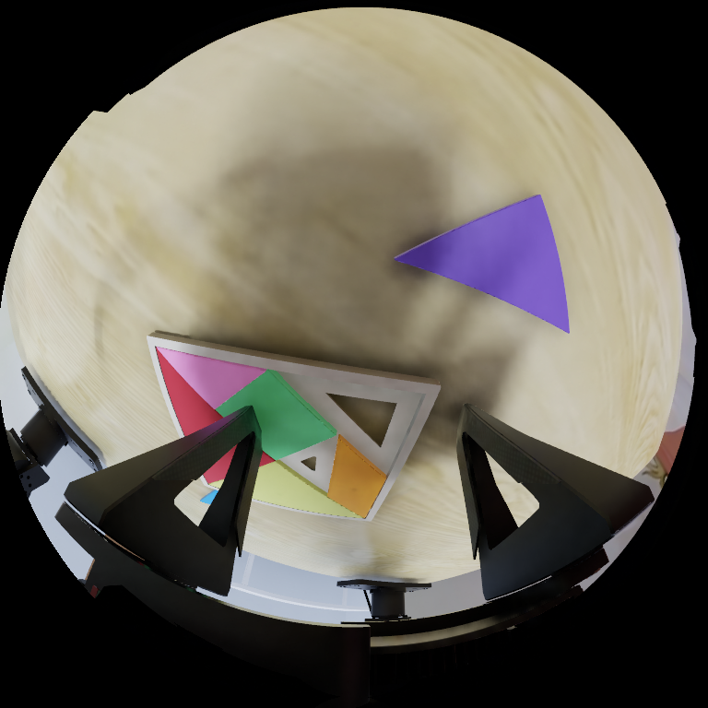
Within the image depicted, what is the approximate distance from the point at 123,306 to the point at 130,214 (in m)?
0.05

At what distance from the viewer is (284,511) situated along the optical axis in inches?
6.36

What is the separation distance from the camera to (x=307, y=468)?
121mm

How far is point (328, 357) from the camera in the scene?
90 mm

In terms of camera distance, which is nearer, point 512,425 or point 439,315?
point 439,315

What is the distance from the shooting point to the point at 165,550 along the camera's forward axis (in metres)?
0.04

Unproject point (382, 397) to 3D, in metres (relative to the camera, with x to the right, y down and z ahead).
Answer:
(0.011, 0.017, 0.094)

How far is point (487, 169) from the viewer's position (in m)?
0.05

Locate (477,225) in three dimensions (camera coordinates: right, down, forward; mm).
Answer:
(37, -39, 60)

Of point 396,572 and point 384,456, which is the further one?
point 396,572

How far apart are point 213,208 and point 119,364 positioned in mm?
115

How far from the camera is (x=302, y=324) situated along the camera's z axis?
0.275 ft

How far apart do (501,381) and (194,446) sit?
115 millimetres

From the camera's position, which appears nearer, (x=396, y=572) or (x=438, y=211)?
(x=438, y=211)

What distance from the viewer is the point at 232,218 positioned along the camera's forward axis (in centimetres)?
6.6

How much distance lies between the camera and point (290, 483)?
125 mm

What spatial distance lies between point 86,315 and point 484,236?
206mm
